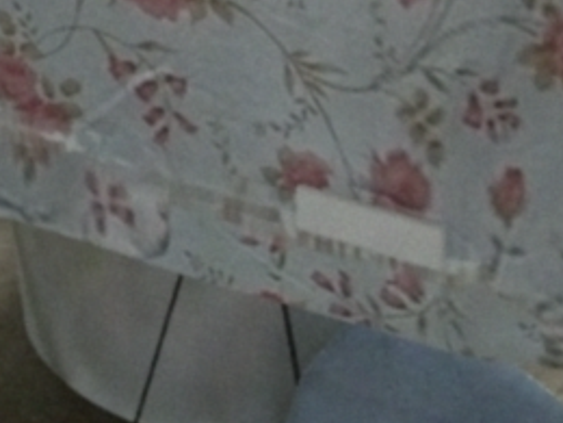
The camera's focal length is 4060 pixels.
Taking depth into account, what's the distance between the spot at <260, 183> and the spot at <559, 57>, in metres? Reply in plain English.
I'd say 0.31 meters.
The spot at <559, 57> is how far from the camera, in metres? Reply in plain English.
It's roughly 3.18 meters from the lens.
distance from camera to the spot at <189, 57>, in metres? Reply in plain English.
3.34 meters.
